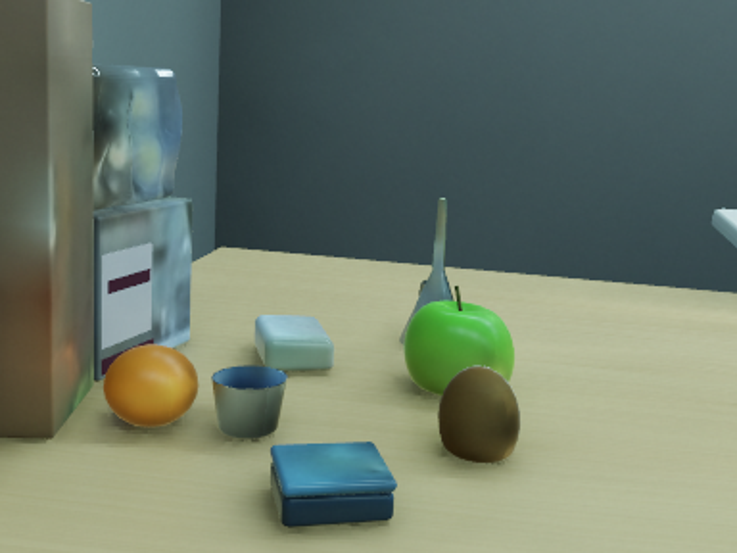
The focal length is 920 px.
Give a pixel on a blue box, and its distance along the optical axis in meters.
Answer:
[373, 505], 0.482 meters

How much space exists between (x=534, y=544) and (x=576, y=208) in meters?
2.314

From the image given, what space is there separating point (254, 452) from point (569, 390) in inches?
10.75

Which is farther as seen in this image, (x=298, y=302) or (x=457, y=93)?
(x=457, y=93)

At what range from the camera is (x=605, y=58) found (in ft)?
8.532

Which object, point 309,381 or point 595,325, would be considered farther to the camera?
point 595,325

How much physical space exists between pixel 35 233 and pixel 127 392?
0.112 meters

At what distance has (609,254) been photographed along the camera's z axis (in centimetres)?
270.8

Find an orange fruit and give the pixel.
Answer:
(146, 386)

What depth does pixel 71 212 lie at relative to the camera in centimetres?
58.9

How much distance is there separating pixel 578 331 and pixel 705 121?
1915mm

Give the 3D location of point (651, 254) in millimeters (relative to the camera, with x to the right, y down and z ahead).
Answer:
(841, -66, 2686)

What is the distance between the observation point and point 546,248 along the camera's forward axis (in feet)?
8.980

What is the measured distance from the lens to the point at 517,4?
2.614 metres

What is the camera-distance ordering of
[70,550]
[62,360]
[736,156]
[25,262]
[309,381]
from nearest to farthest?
[70,550] < [25,262] < [62,360] < [309,381] < [736,156]

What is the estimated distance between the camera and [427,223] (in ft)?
9.135

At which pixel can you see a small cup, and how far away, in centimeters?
(254, 415), 58.0 centimeters

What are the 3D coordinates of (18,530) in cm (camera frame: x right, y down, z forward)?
(-17.2, 12.5, 46.2)

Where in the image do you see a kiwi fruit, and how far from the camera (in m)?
(480, 413), 0.558 m

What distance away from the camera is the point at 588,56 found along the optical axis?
2.608 m

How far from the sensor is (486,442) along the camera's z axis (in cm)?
56.0
